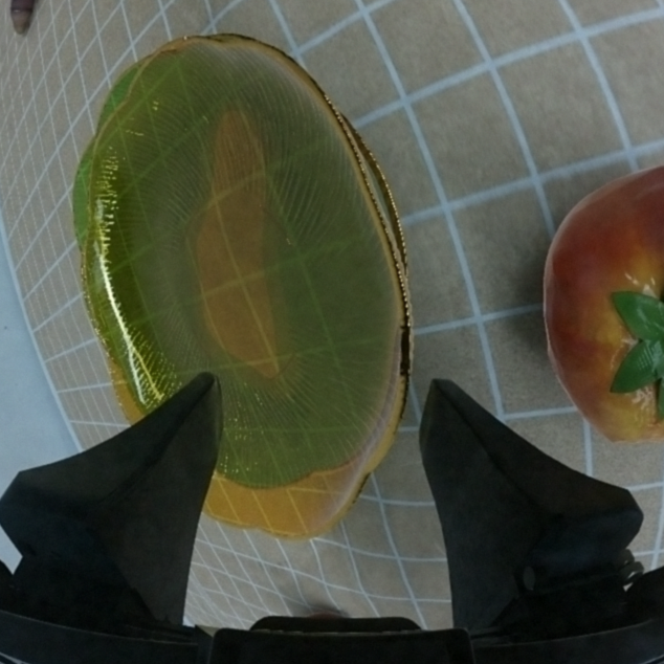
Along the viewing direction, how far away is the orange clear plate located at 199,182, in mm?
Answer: The camera sees the orange clear plate located at 199,182 at a depth of 205mm.
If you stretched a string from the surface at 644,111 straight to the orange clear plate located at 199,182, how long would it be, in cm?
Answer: A straight line from the surface at 644,111 to the orange clear plate located at 199,182 would be 21.2cm long.
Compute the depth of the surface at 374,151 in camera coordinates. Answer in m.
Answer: The camera sees the surface at 374,151 at a depth of 0.162m.
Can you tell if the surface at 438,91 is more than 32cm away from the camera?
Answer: No.
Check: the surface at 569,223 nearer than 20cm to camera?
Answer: Yes.
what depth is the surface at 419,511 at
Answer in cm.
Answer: The surface at 419,511 sits 20.8cm from the camera.
